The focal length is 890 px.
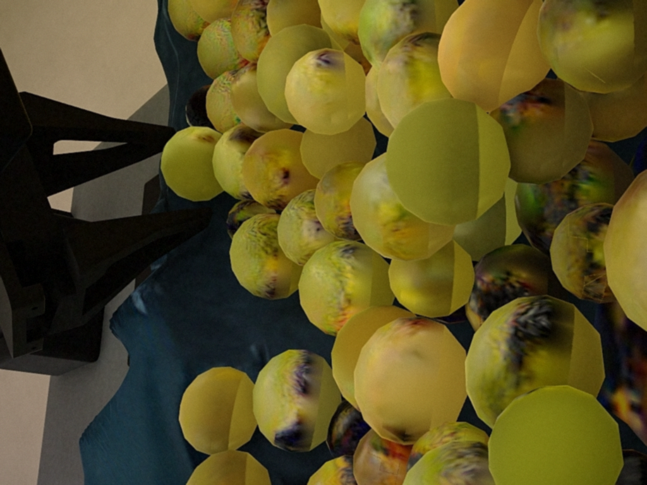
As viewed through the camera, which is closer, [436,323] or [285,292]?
[436,323]

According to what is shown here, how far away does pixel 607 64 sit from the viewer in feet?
0.643

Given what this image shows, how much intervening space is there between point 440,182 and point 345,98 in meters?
0.091

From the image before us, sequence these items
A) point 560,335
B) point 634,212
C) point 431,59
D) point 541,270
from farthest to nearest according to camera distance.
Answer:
point 541,270 > point 431,59 > point 560,335 > point 634,212

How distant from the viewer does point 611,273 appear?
0.152m

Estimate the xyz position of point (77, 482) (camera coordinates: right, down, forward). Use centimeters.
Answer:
(-26.3, 25.7, 95.1)

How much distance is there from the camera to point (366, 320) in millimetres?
276

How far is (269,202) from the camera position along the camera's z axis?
35.8cm

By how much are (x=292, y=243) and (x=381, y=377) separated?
0.350 feet

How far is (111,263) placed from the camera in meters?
0.375

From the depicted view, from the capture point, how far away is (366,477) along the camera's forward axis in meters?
0.256

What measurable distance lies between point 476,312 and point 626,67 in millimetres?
98

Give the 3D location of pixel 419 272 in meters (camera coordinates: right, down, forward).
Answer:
(0.029, 0.009, 0.267)

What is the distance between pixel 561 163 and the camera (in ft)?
0.714

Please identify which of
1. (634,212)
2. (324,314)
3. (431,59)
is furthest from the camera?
(324,314)

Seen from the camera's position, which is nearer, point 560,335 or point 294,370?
point 560,335

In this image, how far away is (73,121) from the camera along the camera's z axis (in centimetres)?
39.4

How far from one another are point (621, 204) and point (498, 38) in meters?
0.073

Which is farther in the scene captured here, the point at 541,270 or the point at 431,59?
the point at 541,270

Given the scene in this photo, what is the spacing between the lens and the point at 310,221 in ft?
1.079

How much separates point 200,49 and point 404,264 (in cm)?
21.1

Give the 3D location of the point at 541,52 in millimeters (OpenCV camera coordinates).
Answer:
(51, -44, 208)

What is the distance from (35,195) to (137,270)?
0.066m
